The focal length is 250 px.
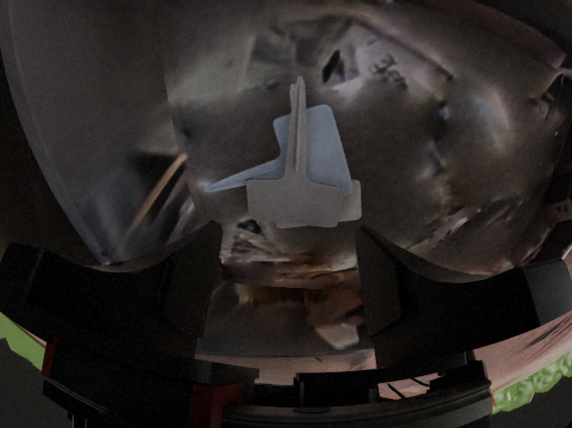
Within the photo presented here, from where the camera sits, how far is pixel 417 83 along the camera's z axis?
0.11 metres

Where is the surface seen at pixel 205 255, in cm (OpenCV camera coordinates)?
(-4.1, 2.1, 12.2)

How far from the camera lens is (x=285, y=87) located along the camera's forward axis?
0.12 metres

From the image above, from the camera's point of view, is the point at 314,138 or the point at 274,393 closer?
the point at 274,393

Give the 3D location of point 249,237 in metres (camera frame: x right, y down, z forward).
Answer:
(-0.029, 0.019, 0.196)

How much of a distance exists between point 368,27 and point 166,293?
15.1cm

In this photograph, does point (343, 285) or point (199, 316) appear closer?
point (199, 316)

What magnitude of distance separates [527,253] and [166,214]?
1.083ft

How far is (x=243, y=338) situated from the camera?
20.4cm

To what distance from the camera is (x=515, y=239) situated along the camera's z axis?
180 mm

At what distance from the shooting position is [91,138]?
0.275 ft

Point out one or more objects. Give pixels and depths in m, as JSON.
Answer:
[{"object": "grey rounded rectangle", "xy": [286, 197], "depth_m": 0.162}]

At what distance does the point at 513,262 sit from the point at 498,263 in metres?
0.02

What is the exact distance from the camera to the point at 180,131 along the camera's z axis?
5.51 inches

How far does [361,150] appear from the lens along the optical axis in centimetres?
14.2

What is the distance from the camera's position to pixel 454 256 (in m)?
0.20

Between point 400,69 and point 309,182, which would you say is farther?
point 309,182

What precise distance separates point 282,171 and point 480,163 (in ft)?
0.46
